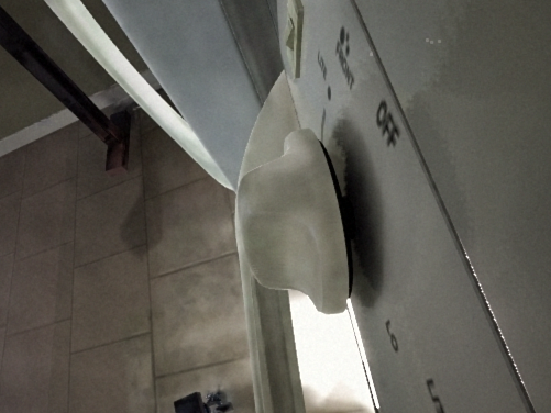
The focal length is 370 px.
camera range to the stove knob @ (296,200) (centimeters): 7.9
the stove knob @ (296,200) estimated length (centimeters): 4.5
